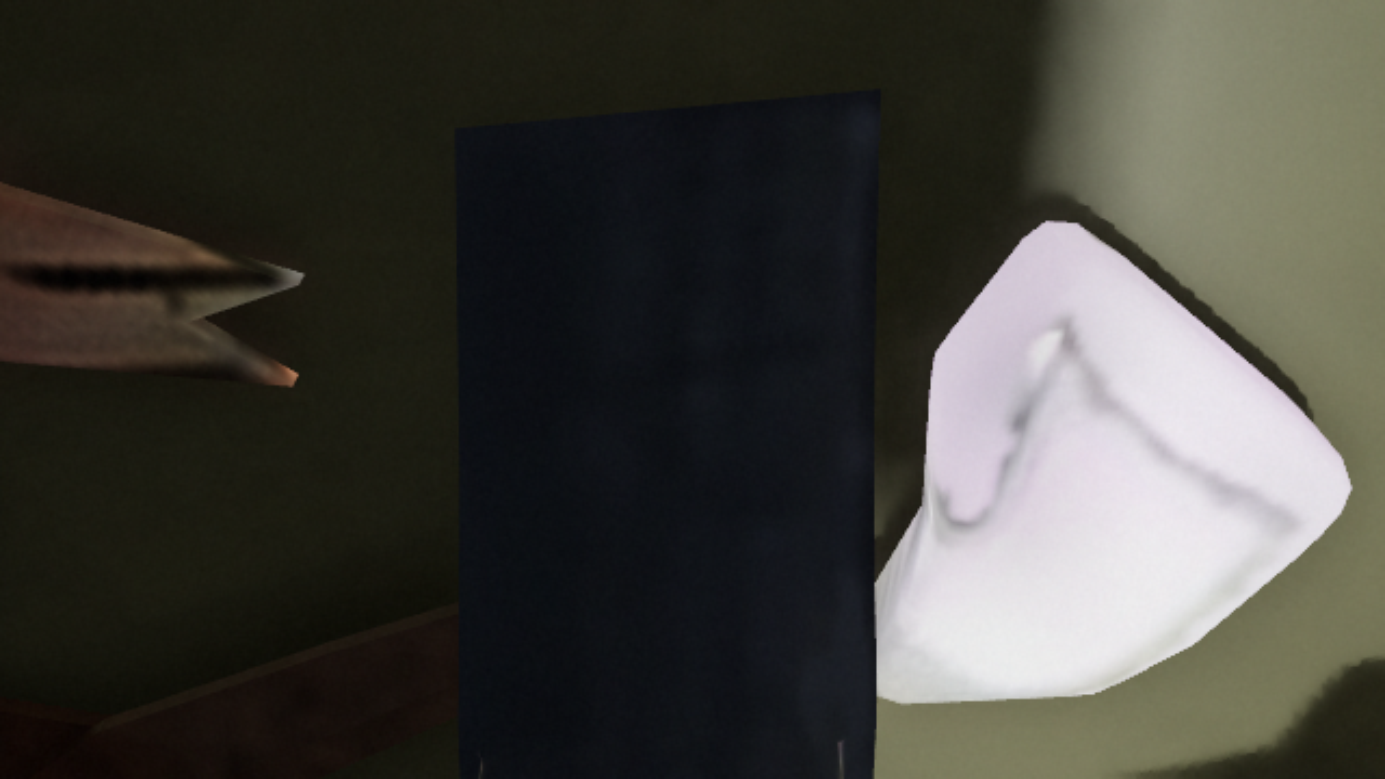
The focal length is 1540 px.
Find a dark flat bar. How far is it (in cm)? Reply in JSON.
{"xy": [747, 399], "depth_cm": 9.6}
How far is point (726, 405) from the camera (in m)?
0.096
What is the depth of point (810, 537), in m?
0.097
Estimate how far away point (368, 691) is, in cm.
17.5
